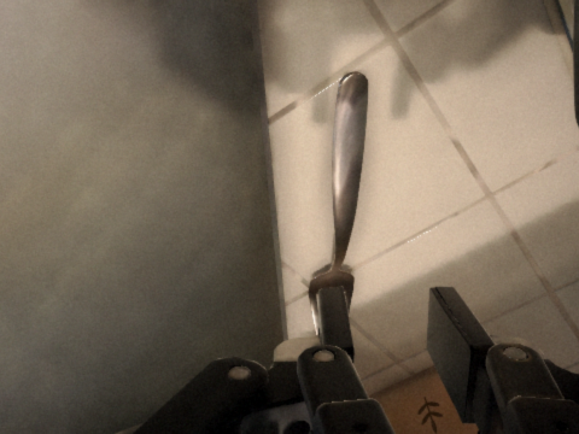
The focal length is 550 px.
Query: If I'm looking through this camera, how far away is the fork @ (345, 164)? Give it in metres.
Result: 0.253 m.
Query: Please determine whether the spot at (168, 338) is closer to the camera than the spot at (211, 116). (yes/no)
Result: No.
Query: Find the depth of the spot at (335, 25). Give it in metres.
Result: 0.215 m.
